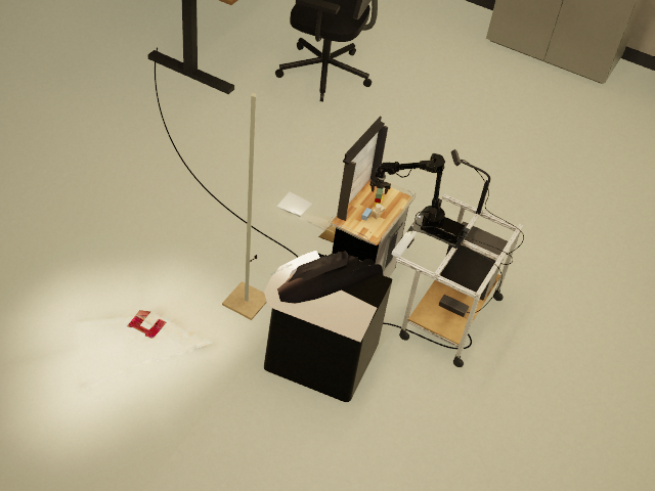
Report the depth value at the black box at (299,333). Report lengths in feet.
13.2

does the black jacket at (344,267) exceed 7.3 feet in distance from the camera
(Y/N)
Y

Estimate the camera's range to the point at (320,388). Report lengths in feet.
13.9

